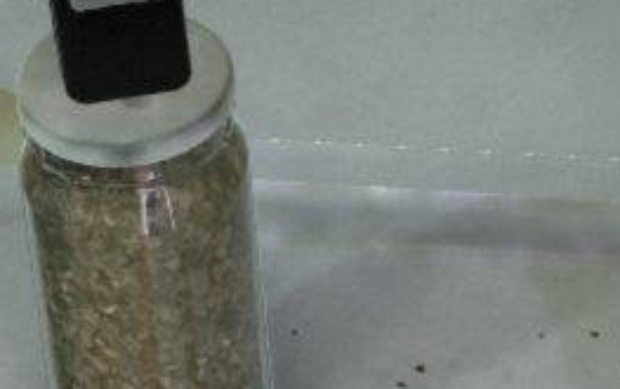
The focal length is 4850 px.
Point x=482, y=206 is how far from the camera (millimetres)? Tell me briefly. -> Measured from the camera, point x=482, y=206 is 977 millimeters away.
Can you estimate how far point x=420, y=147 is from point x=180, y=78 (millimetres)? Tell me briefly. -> distance from point x=180, y=78 to point x=420, y=147 is roughly 273 millimeters
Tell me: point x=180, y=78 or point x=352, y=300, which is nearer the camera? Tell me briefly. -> Comparing point x=180, y=78 and point x=352, y=300, the smaller distance from the camera belongs to point x=180, y=78.
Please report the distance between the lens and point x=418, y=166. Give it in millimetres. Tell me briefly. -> From the lens, point x=418, y=166 is about 1054 millimeters away.
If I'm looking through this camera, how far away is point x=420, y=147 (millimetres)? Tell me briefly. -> Relative to the camera, point x=420, y=147 sits at a depth of 1097 millimeters.
